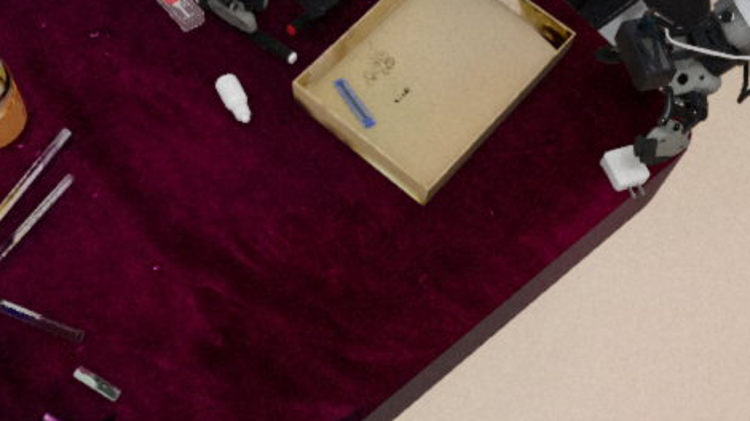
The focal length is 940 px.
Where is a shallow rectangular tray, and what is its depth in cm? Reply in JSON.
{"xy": [430, 50], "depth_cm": 120.0}
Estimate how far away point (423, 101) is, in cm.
116.1
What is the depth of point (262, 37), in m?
1.15
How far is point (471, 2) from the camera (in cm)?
124.8
